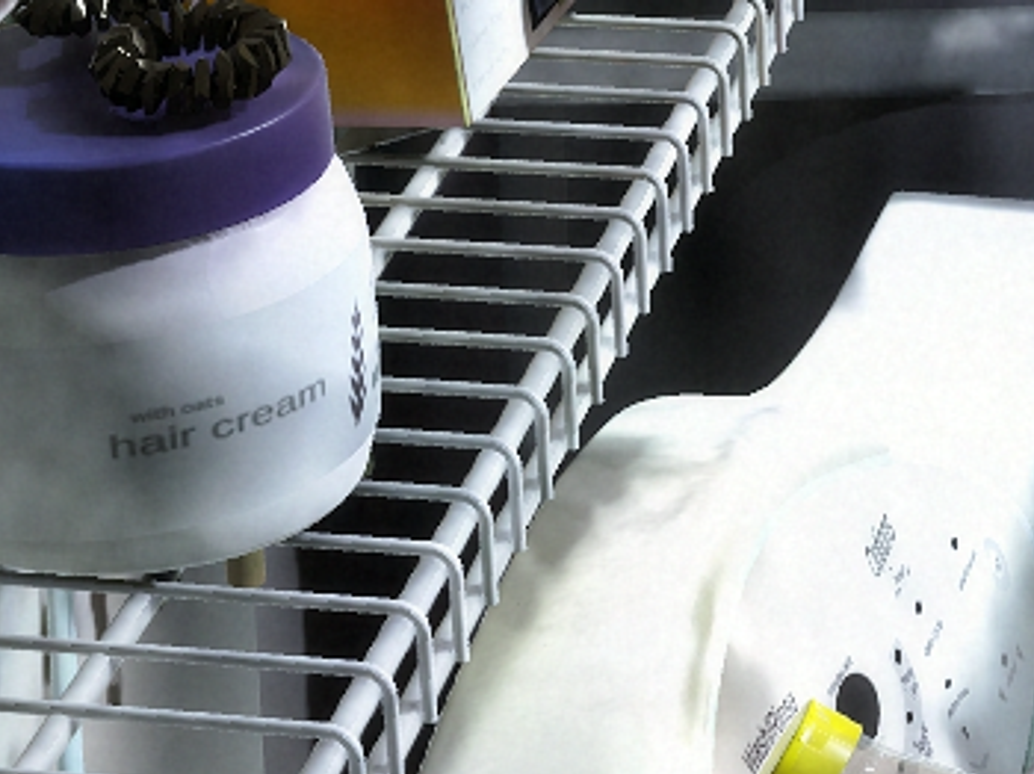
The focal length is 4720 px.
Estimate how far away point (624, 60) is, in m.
1.16
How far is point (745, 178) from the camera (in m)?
1.88
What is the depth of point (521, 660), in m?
1.24
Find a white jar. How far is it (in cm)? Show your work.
Location: (7, 418)
Opposite edges: (110, 251), (147, 573)
Size in the image = sqrt((147 - 110)^2 + (573 - 251)^2) = 324 px
Real size ≈ 6.4 cm
Depth = focal length * real size / size in the image = 4720 * 6.4 / 324 = 93.2 cm
